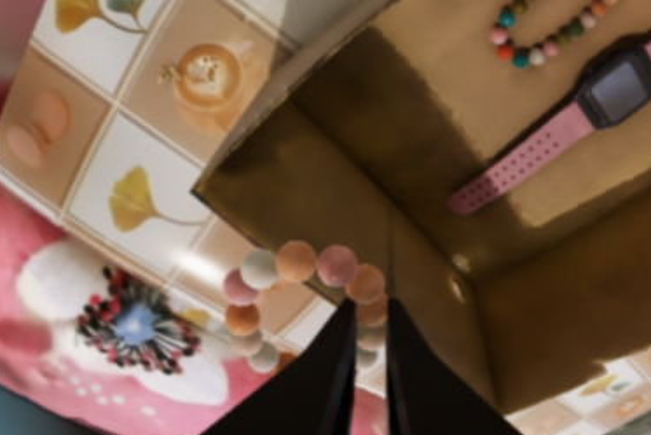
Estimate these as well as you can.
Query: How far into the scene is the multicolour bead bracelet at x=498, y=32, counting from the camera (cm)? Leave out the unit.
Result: 20.8
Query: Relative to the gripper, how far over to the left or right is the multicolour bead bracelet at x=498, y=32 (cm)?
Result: 6.4 to the right
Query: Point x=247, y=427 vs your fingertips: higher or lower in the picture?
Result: lower
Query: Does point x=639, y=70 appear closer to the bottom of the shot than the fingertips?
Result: no
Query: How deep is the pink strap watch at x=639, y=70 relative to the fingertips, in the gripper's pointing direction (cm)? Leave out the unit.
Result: 14.4
